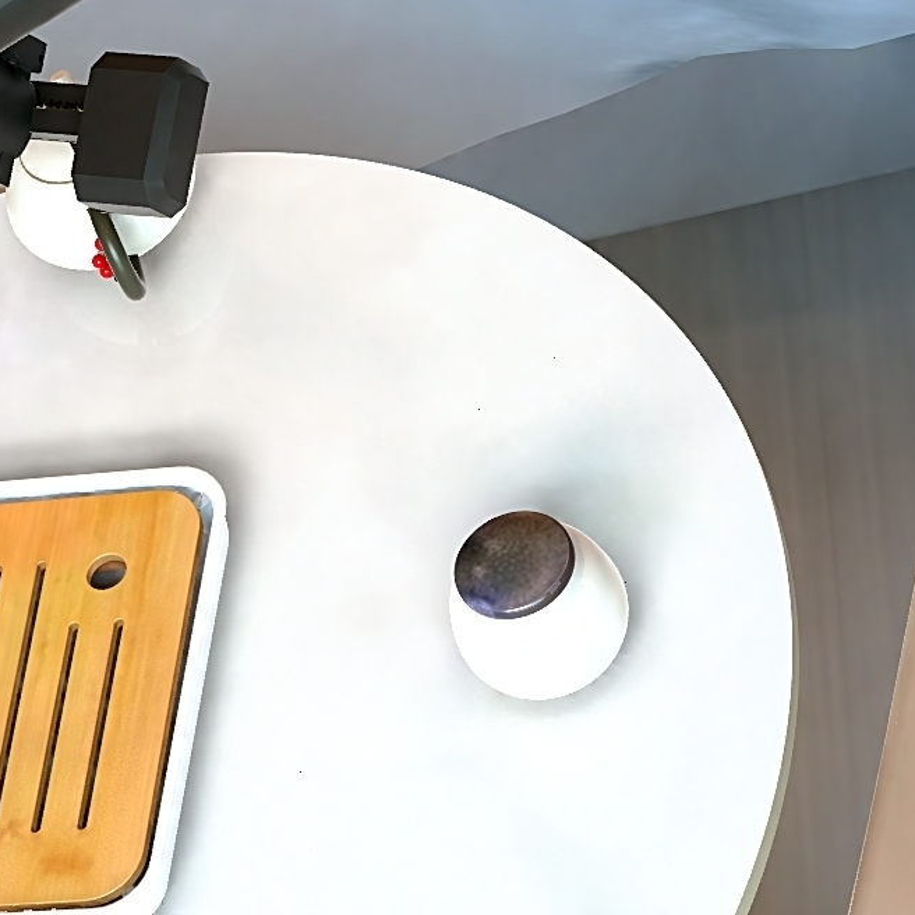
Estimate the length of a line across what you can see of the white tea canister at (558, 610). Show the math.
Physical size ≈ 6.6 cm
Opposite edges: (466, 659), (622, 577)
Apparent size = √((622 − 466)² + (659 − 577)²) = 176 px
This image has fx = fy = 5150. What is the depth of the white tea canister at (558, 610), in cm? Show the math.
Distance = focal length × physical size ÷ apparent size = 5150 × 6.6 ÷ 176 = 193.1 cm
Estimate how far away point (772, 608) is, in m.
1.943
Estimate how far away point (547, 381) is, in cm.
204.9
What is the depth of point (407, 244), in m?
2.119
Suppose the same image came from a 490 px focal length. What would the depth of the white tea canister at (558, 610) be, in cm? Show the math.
Distance = focal length × physical size ÷ apparent size = 490 × 6.6 ÷ 176 = 18.4 cm
